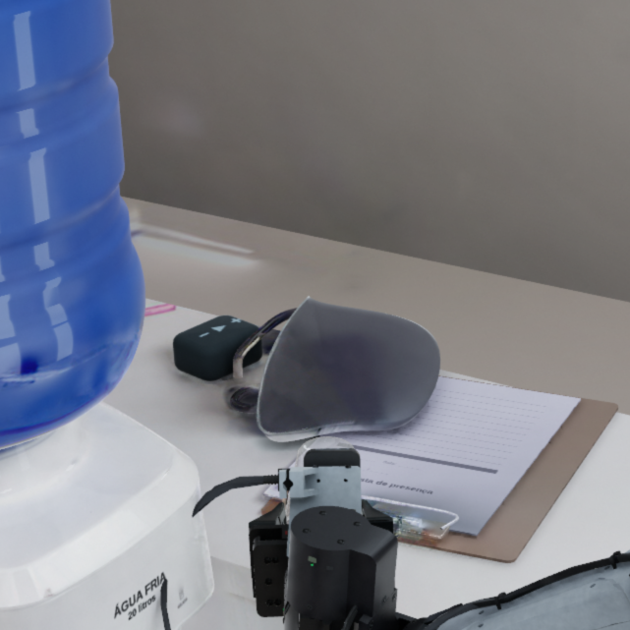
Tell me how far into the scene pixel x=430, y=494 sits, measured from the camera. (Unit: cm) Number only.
177

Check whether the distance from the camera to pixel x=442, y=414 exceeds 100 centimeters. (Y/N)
Y

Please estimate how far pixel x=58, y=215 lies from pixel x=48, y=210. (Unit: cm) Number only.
1

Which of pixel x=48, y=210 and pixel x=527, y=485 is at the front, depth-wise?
pixel x=48, y=210

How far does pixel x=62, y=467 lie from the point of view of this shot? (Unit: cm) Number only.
140

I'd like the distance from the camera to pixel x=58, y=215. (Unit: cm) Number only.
126

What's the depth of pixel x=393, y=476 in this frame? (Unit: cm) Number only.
181

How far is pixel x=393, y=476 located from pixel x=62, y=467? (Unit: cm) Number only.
48

